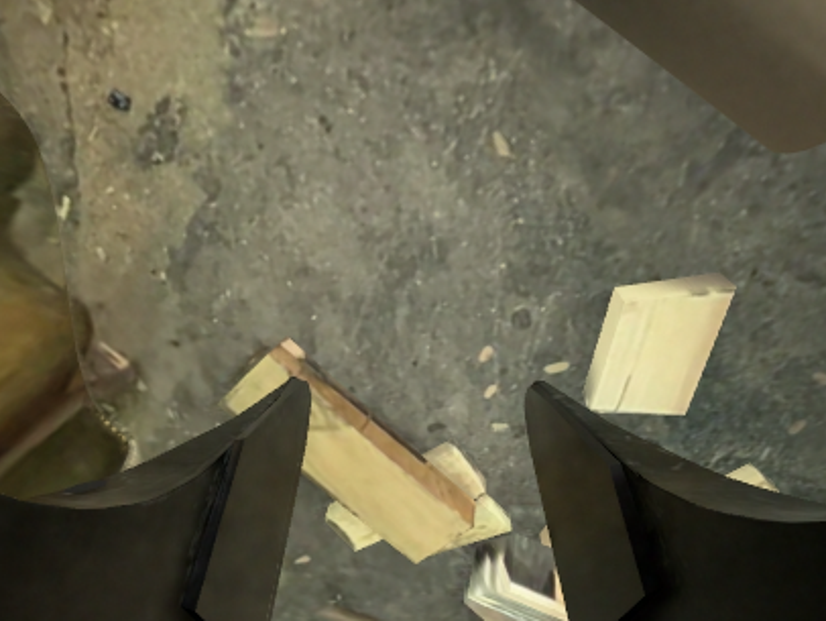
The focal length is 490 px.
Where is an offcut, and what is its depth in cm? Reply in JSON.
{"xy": [643, 357], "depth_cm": 17.1}
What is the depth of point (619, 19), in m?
0.125
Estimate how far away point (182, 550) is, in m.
0.074
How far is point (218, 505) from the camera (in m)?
0.086
